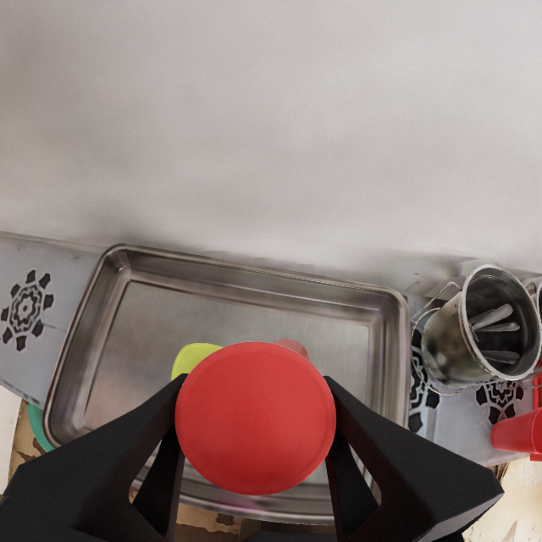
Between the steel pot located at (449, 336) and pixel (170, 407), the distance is 350mm.
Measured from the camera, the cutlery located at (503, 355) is 288mm away.
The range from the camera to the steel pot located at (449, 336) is 305mm.
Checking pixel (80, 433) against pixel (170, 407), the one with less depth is pixel (170, 407).
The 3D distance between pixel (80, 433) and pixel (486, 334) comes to 663mm.
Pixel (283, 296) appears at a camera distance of 425mm.
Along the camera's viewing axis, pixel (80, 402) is 320mm out.
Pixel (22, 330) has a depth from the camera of 362mm.
